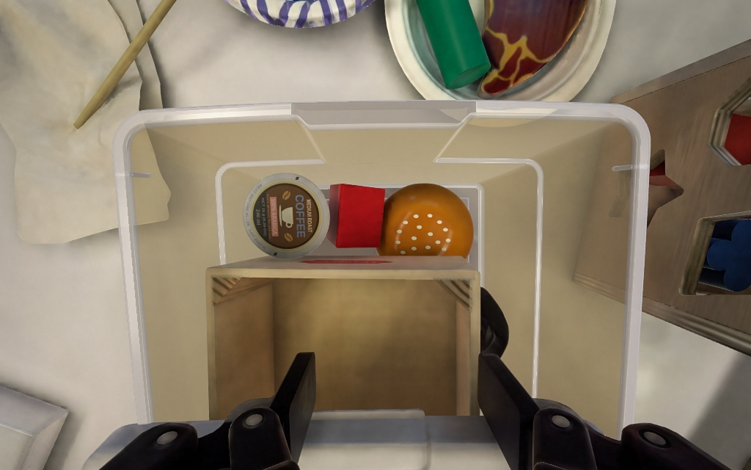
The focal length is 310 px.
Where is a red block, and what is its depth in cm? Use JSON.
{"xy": [361, 228], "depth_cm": 19.7}
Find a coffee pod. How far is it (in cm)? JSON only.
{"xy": [279, 219], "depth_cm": 18.0}
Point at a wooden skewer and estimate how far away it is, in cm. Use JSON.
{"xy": [96, 105], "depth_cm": 19.9}
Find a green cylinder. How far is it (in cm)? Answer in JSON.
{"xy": [466, 56], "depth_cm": 18.6}
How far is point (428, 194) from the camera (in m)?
0.210
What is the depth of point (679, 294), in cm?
15.7
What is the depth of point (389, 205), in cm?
21.4
